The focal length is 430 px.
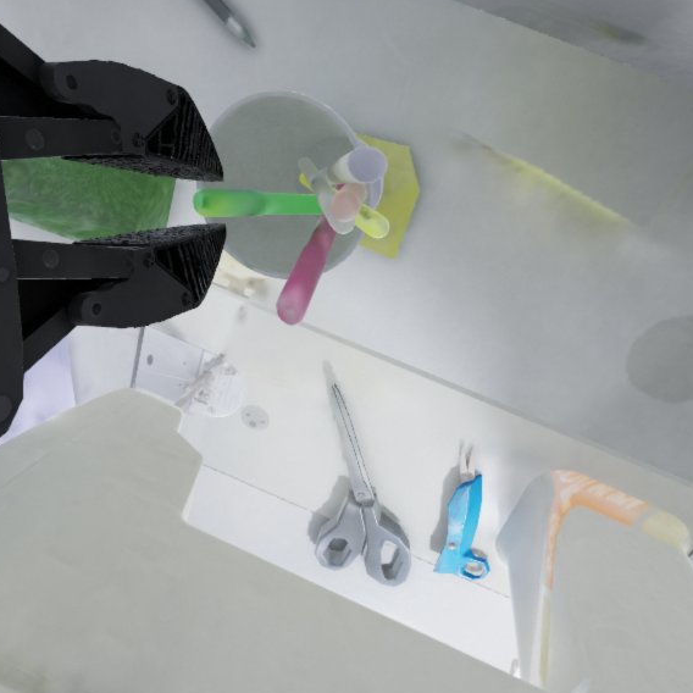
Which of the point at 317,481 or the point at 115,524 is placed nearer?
the point at 115,524

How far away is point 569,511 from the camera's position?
320mm

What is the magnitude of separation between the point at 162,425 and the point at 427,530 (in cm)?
24.4

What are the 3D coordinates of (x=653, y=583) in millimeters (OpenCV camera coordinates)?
(197, 144, 284)

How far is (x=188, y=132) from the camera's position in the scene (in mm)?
143

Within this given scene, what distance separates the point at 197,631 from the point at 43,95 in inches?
7.87

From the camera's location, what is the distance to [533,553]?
33.3 cm

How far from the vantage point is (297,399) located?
37.0 centimetres

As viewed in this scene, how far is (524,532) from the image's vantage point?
356 millimetres

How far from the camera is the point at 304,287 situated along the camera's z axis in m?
0.18

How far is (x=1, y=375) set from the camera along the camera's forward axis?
0.249 feet

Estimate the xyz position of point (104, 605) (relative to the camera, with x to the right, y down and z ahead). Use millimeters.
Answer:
(-94, 98, 198)

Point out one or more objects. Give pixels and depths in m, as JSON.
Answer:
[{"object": "blue thread snips", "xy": [470, 506], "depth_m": 0.360}, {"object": "green marker", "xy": [249, 205], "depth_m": 0.206}, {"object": "grey scissors", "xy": [355, 515], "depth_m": 0.389}]

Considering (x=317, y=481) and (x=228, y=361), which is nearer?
(x=228, y=361)

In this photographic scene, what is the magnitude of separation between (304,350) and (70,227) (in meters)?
0.19

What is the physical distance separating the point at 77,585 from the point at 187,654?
0.173ft

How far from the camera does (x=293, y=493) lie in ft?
1.37
